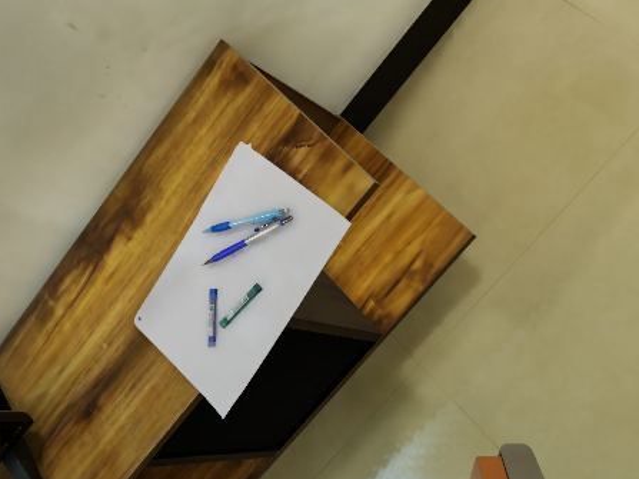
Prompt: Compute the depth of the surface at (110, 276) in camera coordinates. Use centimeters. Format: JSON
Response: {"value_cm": 112.5}

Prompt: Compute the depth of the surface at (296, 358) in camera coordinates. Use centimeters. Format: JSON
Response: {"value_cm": 114.7}

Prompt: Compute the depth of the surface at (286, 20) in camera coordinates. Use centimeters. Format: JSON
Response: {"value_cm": 116.2}

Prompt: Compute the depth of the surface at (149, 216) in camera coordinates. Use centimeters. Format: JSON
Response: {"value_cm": 110.7}

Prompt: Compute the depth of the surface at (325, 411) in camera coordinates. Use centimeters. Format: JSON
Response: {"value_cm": 141.0}

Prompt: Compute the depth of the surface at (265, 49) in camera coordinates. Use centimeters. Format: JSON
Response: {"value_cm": 117.3}

